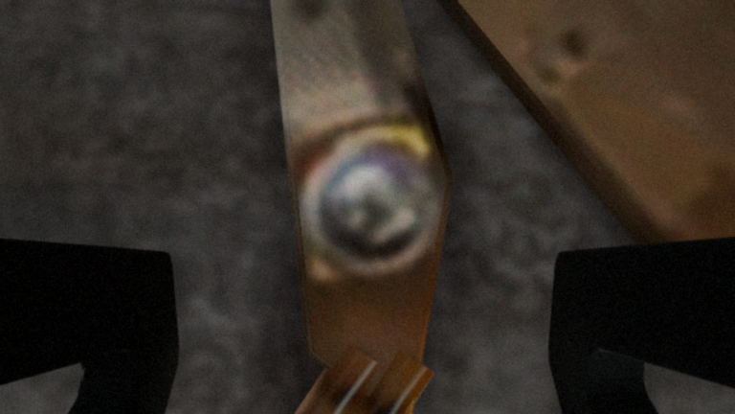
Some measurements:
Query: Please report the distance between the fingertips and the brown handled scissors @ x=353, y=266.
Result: 0.7 cm.
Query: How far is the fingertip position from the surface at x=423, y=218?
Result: 1.4 cm.
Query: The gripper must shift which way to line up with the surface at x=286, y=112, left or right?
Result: Left.
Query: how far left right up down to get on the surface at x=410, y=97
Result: 0.6 cm to the right; 2.3 cm up.
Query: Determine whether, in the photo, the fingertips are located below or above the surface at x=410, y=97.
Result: Below.
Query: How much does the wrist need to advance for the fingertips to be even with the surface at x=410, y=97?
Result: 1.5 cm.
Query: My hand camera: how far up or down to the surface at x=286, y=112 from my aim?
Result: 2.1 cm up.
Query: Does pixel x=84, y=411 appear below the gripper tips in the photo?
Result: Yes.
